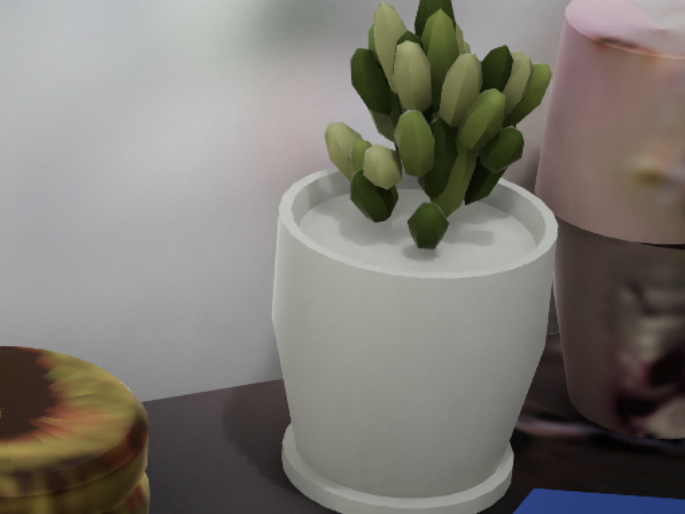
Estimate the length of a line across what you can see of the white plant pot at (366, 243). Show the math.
Real size ~ 6.8 cm
Edges: (277, 234), (554, 253)
Size in the image = sqrt((554 - 277)**2 + (253 - 234)**2) = 278 px
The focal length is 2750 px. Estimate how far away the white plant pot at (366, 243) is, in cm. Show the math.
Depth = focal length * real size / size in the image = 2750 * 6.8 / 278 = 67.3 cm
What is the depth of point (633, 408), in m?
0.733
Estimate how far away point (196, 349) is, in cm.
74.3
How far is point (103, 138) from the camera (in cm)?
70.7
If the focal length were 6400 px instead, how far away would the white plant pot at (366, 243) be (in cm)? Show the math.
Depth = focal length * real size / size in the image = 6400 * 6.8 / 278 = 156.5 cm
